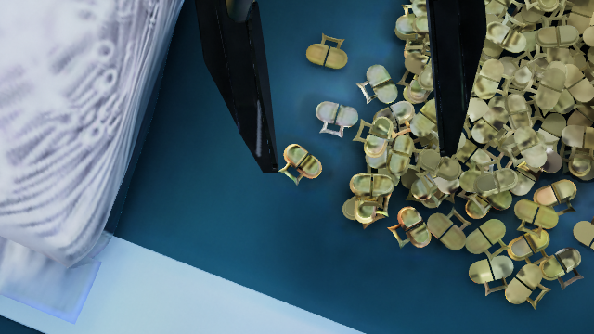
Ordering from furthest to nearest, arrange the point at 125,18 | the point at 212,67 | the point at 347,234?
the point at 347,234 → the point at 125,18 → the point at 212,67

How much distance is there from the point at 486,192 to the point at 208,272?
0.438 ft

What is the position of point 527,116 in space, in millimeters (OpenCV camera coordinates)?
(107, -24, 509)

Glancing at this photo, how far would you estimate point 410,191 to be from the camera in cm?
50.8

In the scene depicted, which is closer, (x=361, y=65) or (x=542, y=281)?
(x=542, y=281)

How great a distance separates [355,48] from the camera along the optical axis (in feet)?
1.748

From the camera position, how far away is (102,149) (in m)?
0.492

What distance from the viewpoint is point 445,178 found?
0.496m

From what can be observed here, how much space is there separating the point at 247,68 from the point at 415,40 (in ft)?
0.741

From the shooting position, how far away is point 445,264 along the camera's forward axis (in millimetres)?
502

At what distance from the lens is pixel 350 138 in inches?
20.52

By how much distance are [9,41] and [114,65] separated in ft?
0.151

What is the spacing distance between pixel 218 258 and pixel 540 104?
16.4 cm

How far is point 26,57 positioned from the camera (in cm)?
47.4

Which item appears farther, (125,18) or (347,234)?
(347,234)

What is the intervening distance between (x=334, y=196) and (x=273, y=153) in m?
0.179

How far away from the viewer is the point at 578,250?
499mm

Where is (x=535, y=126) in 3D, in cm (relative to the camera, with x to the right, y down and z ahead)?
(11.2, -1.9, 51.6)

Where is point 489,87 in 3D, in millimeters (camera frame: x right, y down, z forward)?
(90, -37, 510)

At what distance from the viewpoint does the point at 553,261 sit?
0.496 meters

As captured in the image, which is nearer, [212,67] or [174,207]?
[212,67]

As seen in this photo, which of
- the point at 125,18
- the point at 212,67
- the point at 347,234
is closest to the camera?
the point at 212,67
